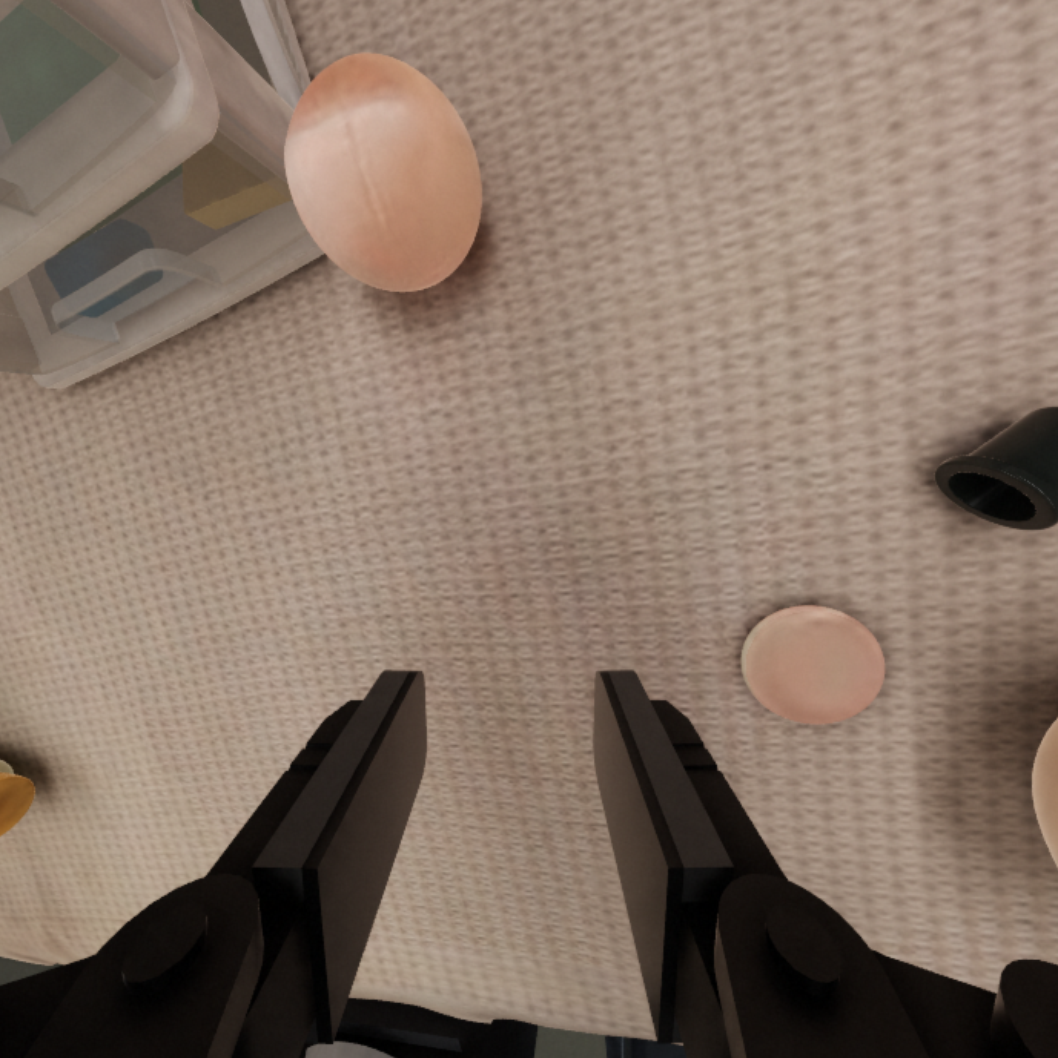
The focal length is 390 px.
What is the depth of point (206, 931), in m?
0.03
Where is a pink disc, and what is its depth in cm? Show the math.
Position in the image: (777, 653)
Edges: (813, 605), (813, 724)
Apparent span = 724 - 605 = 119 px
Real span: about 4.9 cm
Distance = focal length * real span / apparent span = 390 * 4.9 / 119 = 16.1 cm
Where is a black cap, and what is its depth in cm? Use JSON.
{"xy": [1049, 462], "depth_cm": 11.1}
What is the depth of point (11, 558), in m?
0.26
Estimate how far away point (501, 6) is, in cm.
14.7
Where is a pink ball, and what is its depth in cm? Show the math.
Position in the image: (384, 177)
Edges: (299, 216), (467, 132)
Apparent span = sqrt((467 - 299)^2 + (216 - 132)^2) = 188 px
Real span: about 5.8 cm
Distance = focal length * real span / apparent span = 390 * 5.8 / 188 = 12.0 cm
